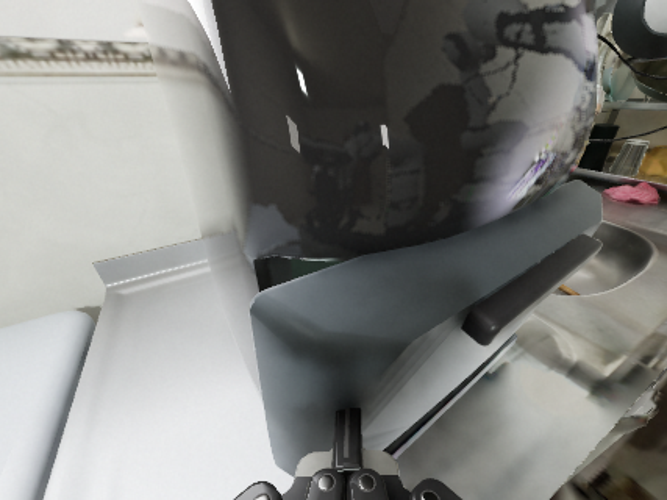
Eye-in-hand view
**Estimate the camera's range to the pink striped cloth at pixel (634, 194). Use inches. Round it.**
27

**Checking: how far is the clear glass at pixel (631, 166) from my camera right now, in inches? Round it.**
32

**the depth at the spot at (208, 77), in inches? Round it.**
4

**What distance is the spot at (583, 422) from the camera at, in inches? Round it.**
10

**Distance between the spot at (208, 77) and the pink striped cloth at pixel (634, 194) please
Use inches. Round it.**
41

